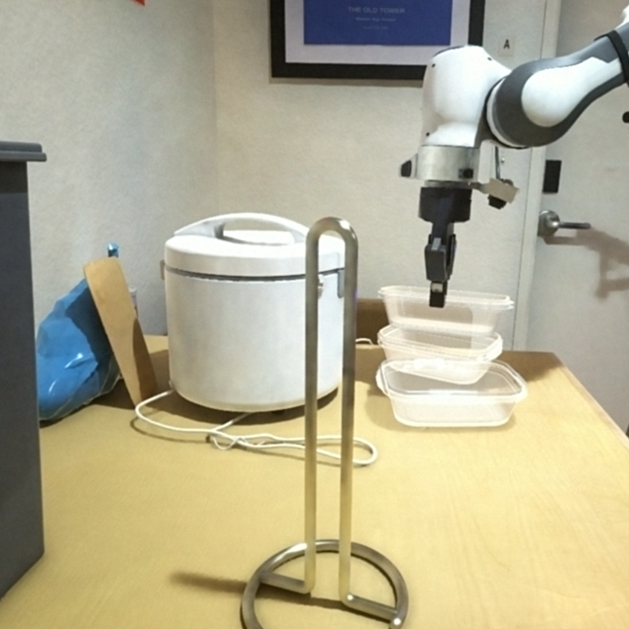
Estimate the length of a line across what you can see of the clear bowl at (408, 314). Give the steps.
True span ≈ 17.3 cm
Opposite edges: (386, 311), (499, 321)
Span in the image = √((499 - 386)² + (321 - 311)²) = 113 px
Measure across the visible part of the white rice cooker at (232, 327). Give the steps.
True span ≈ 28.2 cm
Opposite edges: (230, 410), (235, 213)
Span in the image = √((235 - 230)² + (410 - 213)²) = 197 px
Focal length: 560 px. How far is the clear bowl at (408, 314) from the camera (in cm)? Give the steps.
Distance = focal length × true span / span in the image = 560 × 17.3 / 113 = 85.7 cm
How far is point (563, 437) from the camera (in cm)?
76.7
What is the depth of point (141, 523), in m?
0.553
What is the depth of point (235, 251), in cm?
71.4
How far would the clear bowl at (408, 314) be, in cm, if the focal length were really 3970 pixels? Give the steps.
Distance = focal length × true span / span in the image = 3970 × 17.3 / 113 = 607.8 cm
